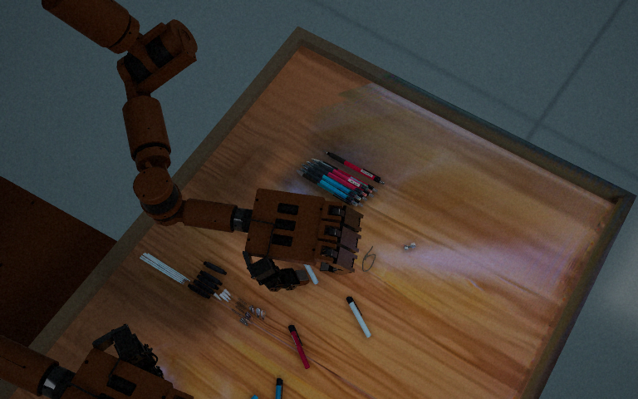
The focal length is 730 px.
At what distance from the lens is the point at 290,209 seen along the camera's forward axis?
1.276m

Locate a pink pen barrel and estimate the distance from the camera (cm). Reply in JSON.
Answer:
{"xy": [301, 352], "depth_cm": 130.9}

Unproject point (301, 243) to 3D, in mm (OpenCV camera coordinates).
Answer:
(-31, 75, 1250)

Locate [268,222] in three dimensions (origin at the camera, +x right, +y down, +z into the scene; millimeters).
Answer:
(-87, 40, 1260)

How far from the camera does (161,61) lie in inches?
53.65

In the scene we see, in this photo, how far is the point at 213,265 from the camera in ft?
4.551

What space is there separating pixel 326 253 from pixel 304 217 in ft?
0.248

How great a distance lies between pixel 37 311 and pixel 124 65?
2.342ft

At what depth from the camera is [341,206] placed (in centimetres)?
125.5

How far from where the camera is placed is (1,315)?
5.744 ft

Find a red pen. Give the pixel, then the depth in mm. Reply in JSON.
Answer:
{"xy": [343, 161], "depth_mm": 1495}

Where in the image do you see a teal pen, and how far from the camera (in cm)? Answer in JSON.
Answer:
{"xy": [312, 170], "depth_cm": 147.8}

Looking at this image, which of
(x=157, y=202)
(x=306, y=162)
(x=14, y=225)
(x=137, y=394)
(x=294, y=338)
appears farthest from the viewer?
(x=14, y=225)

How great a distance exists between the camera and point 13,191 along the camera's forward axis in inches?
75.15

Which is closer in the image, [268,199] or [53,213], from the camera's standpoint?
[268,199]

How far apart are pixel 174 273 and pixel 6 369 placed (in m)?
0.464

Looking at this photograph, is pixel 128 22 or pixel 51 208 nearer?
pixel 128 22

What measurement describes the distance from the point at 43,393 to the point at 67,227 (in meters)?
0.966

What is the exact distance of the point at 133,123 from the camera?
132.3 cm

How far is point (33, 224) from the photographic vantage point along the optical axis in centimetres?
186.3
